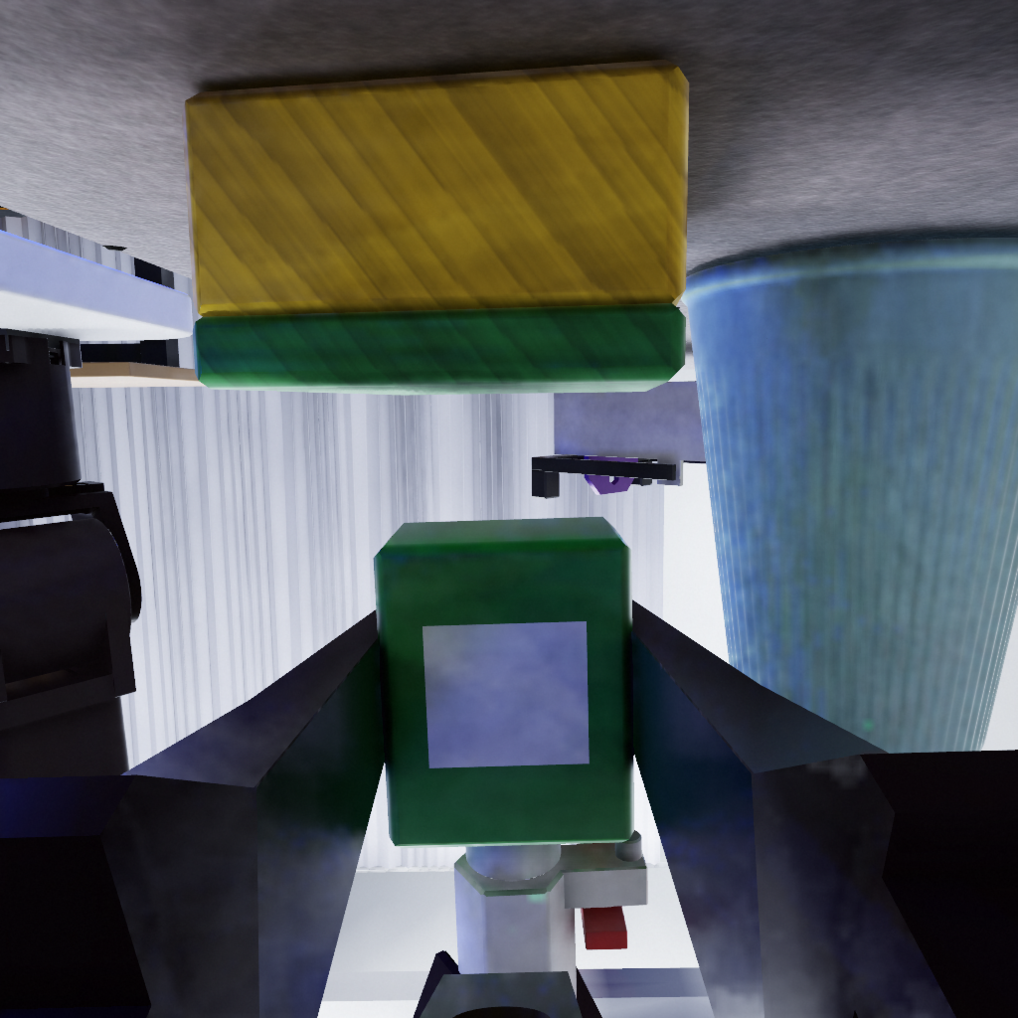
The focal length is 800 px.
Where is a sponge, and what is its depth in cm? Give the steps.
Pixel: (435, 289)
Endpoints: (190, 248), (686, 223)
Apparent size = sqrt((686 - 190)^2 + (248 - 223)^2) = 497 px
Actual size: about 4.5 cm
Distance = focal length * actual size / apparent size = 800 * 4.5 / 497 = 7.2 cm
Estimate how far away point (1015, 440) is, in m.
0.151
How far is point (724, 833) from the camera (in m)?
0.089
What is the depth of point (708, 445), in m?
0.186
